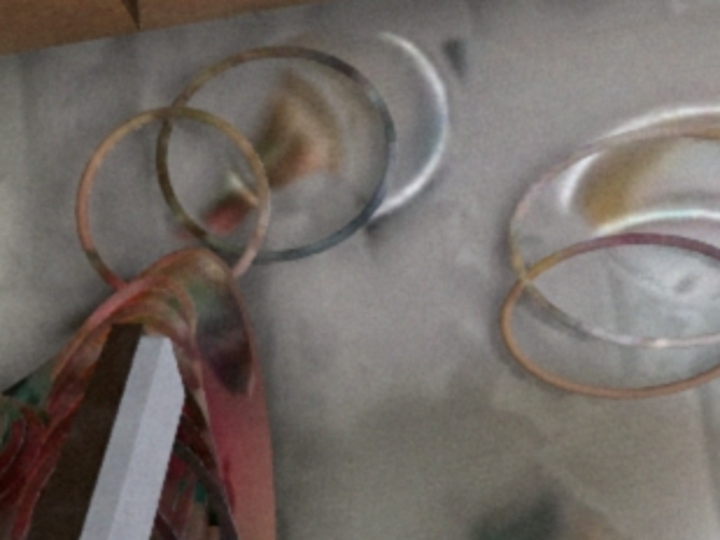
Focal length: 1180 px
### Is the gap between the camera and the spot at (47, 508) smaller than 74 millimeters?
no

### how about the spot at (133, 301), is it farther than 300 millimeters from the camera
no

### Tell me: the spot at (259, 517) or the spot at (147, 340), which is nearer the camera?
the spot at (147, 340)

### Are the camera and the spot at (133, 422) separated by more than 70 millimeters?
yes

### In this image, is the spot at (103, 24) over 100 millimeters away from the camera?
yes

